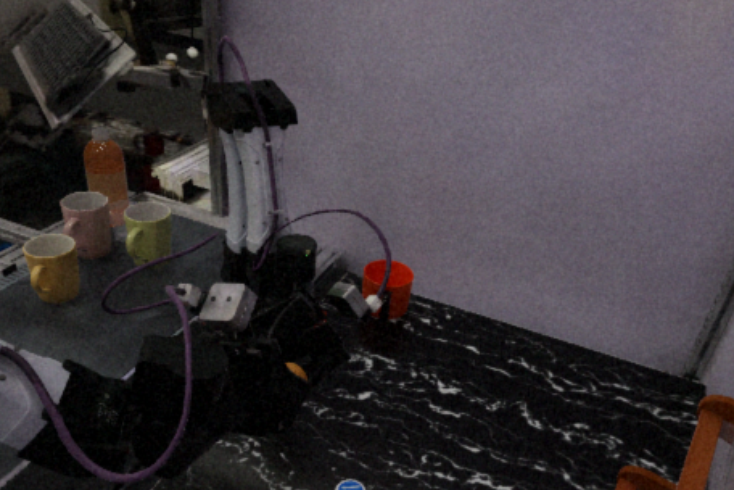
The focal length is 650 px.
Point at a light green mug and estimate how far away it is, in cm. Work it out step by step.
Pixel: (148, 236)
Opposite edges: (127, 233), (170, 233)
Size in pixels = 170 − 127 = 43 px
Physical size ≈ 8.1 cm
Depth = focal length × physical size / size in pixels = 650 × 8.1 / 43 = 122.4 cm
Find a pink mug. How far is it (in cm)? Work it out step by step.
Pixel: (92, 213)
Opposite edges: (83, 192), (88, 259)
Size in pixels = √((88 − 83)² + (259 − 192)²) = 67 px
Physical size ≈ 13.2 cm
Depth = focal length × physical size / size in pixels = 650 × 13.2 / 67 = 128.1 cm
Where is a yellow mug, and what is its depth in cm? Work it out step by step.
Pixel: (63, 268)
Opposite edges: (48, 234), (55, 303)
Size in pixels = √((55 − 48)² + (303 − 234)²) = 69 px
Physical size ≈ 12.2 cm
Depth = focal length × physical size / size in pixels = 650 × 12.2 / 69 = 114.9 cm
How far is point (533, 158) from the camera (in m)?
1.160
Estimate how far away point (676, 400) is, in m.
1.125
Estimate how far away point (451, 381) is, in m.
1.101
